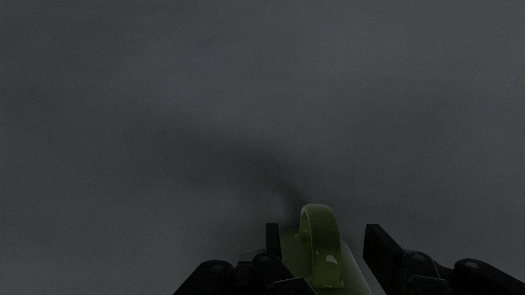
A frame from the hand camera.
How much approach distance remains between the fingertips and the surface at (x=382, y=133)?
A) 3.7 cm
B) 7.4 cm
B
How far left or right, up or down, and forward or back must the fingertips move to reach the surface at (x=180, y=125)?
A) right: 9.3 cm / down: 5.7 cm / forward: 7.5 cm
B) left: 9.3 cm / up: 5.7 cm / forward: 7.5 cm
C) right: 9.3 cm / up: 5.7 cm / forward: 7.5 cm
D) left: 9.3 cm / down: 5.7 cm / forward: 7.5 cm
B
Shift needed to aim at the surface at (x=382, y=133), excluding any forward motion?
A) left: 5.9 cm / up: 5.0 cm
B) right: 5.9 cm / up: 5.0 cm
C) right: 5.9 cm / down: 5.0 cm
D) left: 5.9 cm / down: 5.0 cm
B
